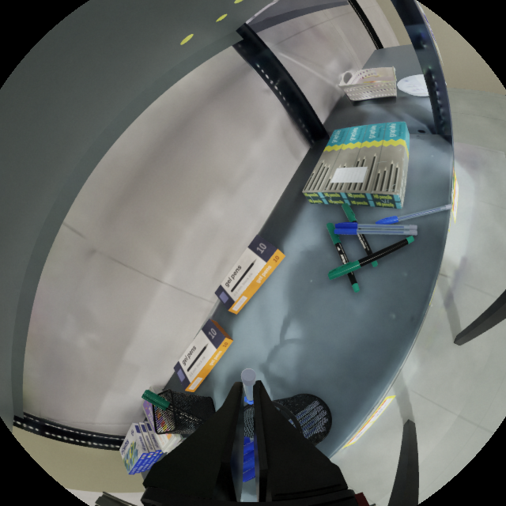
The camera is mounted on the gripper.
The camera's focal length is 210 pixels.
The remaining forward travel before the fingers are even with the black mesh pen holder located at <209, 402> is 22.8 centimeters.
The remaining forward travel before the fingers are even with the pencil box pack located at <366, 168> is 19.5 centimeters.
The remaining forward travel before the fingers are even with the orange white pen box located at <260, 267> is 28.3 centimeters.
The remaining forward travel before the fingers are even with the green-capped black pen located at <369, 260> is 15.1 centimeters.
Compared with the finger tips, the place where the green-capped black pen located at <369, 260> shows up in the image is higher.
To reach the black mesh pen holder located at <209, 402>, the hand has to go left.
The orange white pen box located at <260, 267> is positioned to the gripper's right.
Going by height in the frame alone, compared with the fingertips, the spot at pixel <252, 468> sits lower.
